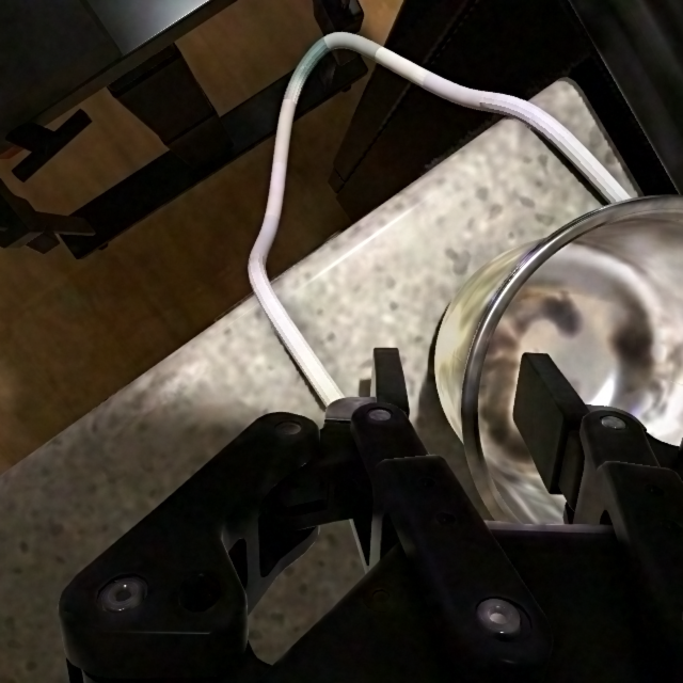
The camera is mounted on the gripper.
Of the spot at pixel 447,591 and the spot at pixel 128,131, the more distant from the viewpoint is the spot at pixel 128,131.
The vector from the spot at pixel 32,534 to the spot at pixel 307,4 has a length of 42 inches.
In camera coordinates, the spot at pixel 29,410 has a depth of 44 inches.
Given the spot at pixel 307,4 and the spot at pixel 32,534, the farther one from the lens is the spot at pixel 307,4.
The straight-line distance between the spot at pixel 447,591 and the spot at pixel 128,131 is 45 inches.
